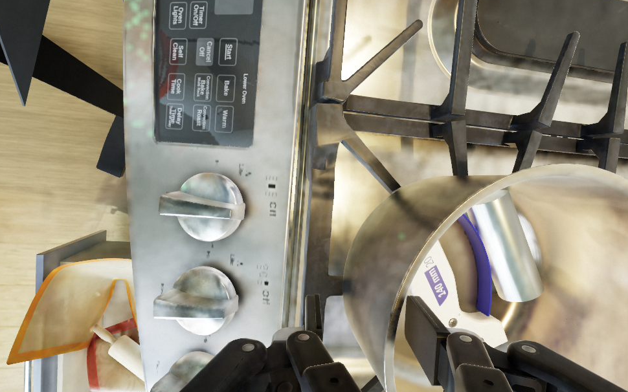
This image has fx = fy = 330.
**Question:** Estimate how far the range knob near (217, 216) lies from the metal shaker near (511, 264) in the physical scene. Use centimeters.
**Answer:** 20.8

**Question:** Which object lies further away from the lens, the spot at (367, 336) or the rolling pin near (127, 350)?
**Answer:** rolling pin near (127, 350)

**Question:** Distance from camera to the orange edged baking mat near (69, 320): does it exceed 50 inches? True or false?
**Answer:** False

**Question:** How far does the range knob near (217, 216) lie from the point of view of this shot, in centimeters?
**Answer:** 22.1

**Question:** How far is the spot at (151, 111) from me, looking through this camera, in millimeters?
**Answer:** 259

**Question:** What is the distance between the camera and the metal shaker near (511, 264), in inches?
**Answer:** 9.2

